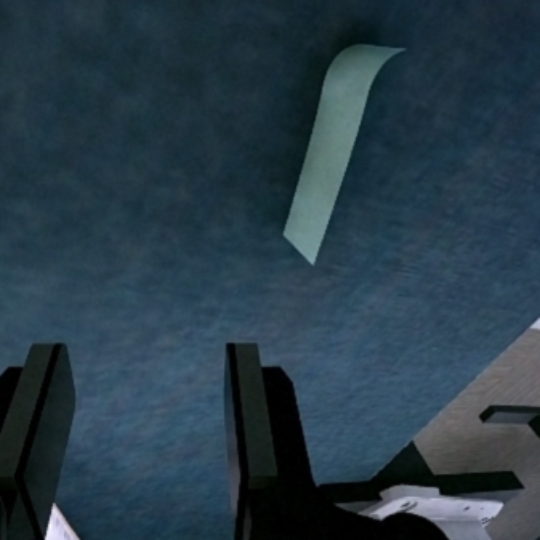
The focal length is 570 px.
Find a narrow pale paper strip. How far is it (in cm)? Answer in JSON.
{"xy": [335, 151], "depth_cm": 17.1}
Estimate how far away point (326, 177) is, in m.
0.18
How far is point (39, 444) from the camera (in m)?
0.11
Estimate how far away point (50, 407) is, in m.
0.12
